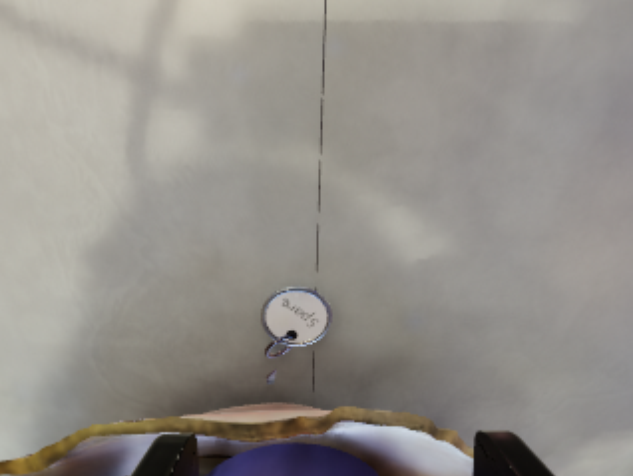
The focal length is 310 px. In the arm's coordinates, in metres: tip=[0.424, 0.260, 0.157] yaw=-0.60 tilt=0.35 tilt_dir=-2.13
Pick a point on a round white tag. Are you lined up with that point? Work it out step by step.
Round white tag: at (285, 311)
Spot straight below the gripper: (320, 275)
Offset right in the picture ≈ -0.015 m
Offset up in the picture ≈ -0.017 m
Picture right, in the arm's axes = (cos(yaw), sin(yaw)) = (cos(-0.60), sin(-0.60)) = (0.825, -0.565)
Picture up, in the arm's axes = (-sin(yaw), cos(yaw)) = (0.565, 0.825)
Move = offset right * picture right + offset up * picture up = -0.015 * (0.825, -0.565) + (-0.017) * (0.565, 0.825) = (-0.022, -0.006) m
Goal = tip + move = (0.424, 0.260) + (-0.022, -0.006) = (0.402, 0.254) m
Length of the move = sqrt((-0.022)^2 + (-0.006)^2) = 0.023 m
Lined up (within 0.02 m)? 0.023 >= 0.02, so no
